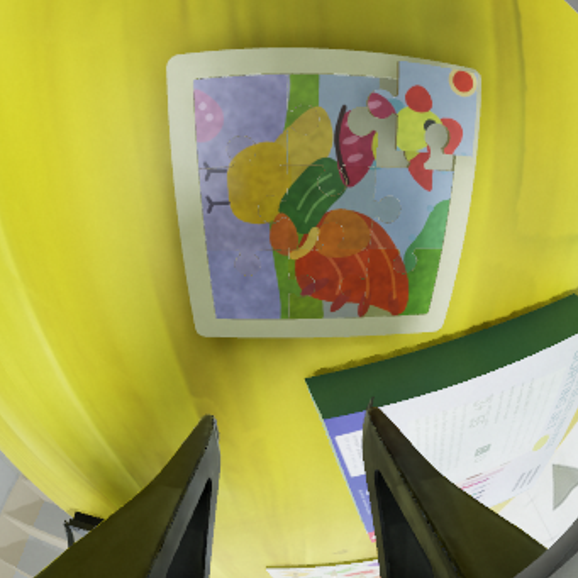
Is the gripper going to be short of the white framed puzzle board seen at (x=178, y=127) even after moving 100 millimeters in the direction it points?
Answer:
no
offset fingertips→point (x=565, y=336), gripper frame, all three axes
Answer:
right by 131 millimeters, up by 5 millimeters, forward by 23 millimeters
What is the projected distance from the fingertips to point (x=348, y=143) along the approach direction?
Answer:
about 44 millimeters
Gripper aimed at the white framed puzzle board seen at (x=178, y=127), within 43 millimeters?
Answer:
no
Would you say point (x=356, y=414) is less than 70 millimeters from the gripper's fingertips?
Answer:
yes
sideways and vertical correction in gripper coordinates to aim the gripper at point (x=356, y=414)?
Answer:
right by 28 millimeters, down by 24 millimeters
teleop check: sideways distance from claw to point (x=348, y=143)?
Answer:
right by 19 millimeters
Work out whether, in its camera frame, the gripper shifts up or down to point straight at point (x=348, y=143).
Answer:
up
